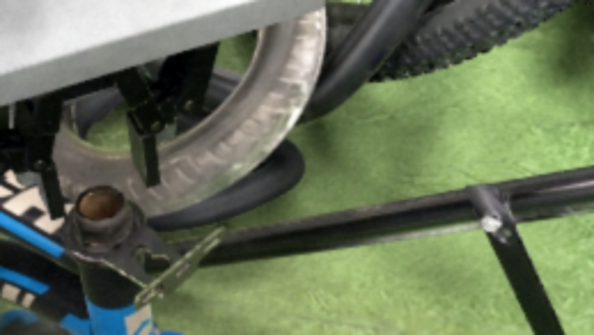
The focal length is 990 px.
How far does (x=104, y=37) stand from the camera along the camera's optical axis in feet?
1.064

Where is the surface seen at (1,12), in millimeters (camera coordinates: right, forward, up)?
(-96, 322, 50)

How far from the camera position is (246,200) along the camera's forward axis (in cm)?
95.2

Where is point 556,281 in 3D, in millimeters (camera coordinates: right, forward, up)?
(257, 991, -114)

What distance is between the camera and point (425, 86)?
112.2 cm

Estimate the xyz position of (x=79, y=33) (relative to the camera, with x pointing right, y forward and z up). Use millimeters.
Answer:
(-71, 323, 43)

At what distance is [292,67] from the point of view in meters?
0.847

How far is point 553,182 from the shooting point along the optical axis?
576 millimetres

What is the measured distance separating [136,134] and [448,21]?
1.329 ft

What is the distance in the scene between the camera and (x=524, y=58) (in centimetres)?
117.7

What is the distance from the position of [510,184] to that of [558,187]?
0.034m

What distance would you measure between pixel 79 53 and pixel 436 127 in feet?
2.614

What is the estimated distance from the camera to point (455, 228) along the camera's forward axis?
0.626m

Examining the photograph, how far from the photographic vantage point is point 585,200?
56.2cm

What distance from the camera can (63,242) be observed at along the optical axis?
1.800ft
